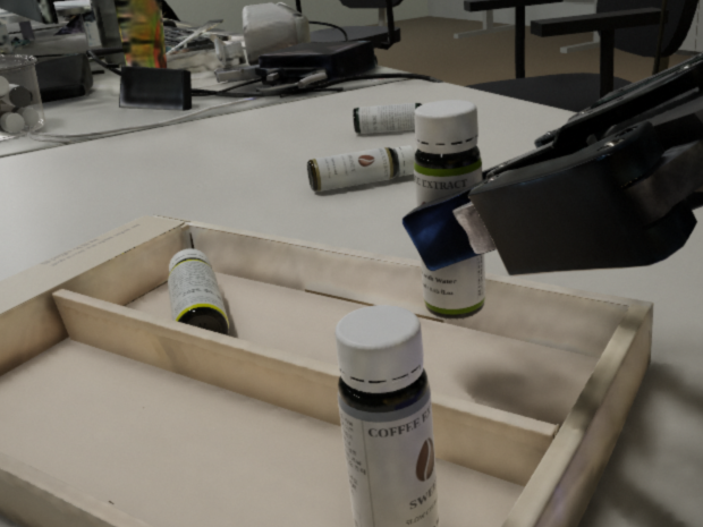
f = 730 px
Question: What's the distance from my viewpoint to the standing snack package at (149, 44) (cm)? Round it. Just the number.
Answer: 100

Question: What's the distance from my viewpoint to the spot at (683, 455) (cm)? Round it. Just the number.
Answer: 24

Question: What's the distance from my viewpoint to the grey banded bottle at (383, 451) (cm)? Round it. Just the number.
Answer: 18

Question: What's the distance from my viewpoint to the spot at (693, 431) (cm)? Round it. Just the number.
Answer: 25

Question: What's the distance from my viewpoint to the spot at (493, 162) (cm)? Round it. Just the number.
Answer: 55

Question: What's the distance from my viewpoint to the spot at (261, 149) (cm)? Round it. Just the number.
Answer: 65

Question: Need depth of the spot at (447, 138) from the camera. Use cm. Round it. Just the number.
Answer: 24

